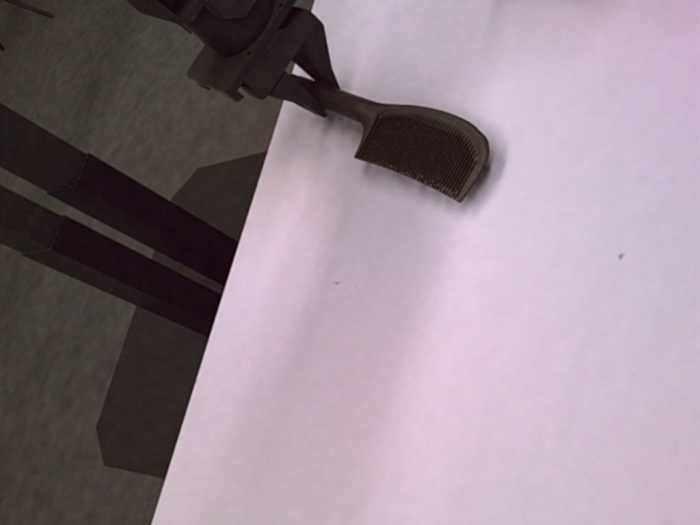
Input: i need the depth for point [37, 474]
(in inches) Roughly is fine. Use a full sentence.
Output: The distance between the lens and point [37, 474] is 70 inches.
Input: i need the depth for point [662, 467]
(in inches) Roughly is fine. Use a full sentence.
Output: The distance between the lens and point [662, 467] is 12 inches.
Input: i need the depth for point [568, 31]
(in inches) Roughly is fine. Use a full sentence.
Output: The distance between the lens and point [568, 31] is 18 inches.
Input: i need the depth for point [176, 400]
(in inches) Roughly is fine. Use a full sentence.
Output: The distance between the lens and point [176, 400] is 46 inches.
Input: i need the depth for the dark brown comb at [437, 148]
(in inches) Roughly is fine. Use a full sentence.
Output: The distance between the lens and the dark brown comb at [437, 148] is 18 inches.
